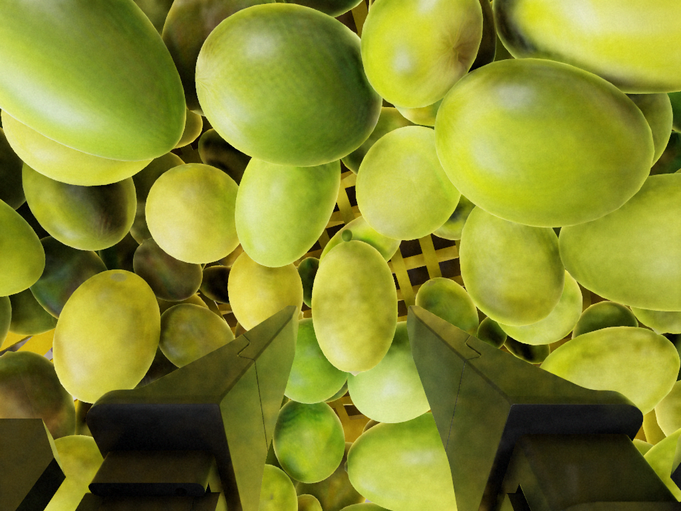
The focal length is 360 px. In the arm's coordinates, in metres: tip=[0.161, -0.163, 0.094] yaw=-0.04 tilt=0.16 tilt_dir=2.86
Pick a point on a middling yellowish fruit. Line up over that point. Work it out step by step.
Middling yellowish fruit: at (185, 203)
Going straight down, the gripper lands at: (361, 272)
Offset right in the picture: about -0.066 m
Offset up in the picture: about 0.042 m
Picture right, in the arm's axes = (cos(yaw), sin(yaw)) = (cos(-0.04), sin(-0.04)) = (0.999, -0.040)
Picture up, in the arm's axes = (-sin(yaw), cos(yaw)) = (0.040, 0.999)
Move = offset right * picture right + offset up * picture up = -0.066 * (0.999, -0.040) + 0.042 * (0.040, 0.999) = (-0.064, 0.045) m
New position = tip + move = (0.161, -0.163) + (-0.064, 0.045) = (0.097, -0.118) m
Length of the move = sqrt((-0.064)^2 + 0.045^2) = 0.078 m
Lined up before moving (within 0.02 m)? 0.078 >= 0.02, so no
